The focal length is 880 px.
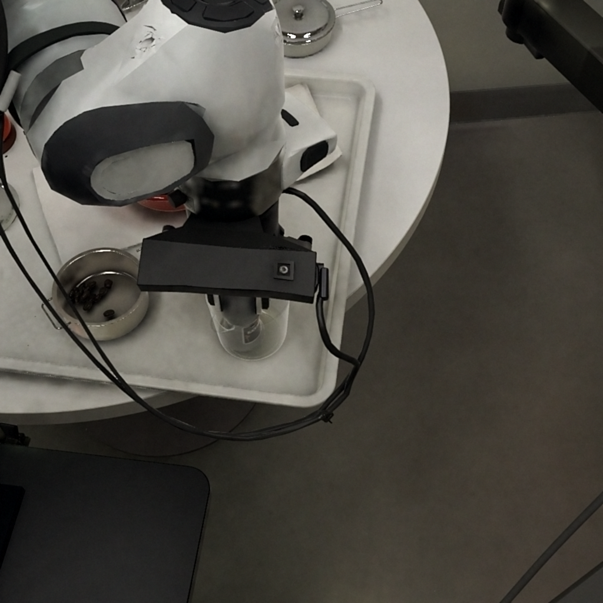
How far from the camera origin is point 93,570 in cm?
70.9

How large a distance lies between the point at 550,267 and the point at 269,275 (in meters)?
1.306

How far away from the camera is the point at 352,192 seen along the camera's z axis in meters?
0.961

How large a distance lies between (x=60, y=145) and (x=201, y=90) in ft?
0.308

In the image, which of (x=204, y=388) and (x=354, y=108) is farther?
(x=354, y=108)

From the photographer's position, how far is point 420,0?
68.58 inches

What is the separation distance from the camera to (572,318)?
1.755 m

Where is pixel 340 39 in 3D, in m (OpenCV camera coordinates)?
(0.050, -0.341, 1.141)

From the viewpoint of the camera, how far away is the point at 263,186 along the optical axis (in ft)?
2.117

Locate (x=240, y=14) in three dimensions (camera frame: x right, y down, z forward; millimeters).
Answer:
(-37, -174, 531)

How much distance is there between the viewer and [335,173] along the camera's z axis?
1010mm

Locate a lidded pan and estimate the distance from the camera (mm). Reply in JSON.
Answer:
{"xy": [301, 50], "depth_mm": 1110}

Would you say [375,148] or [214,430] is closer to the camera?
[375,148]

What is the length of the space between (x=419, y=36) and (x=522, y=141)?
943mm

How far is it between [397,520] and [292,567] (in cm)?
20.1

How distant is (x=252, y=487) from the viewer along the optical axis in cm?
157.1

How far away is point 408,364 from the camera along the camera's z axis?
5.589ft

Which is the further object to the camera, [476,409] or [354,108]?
[476,409]
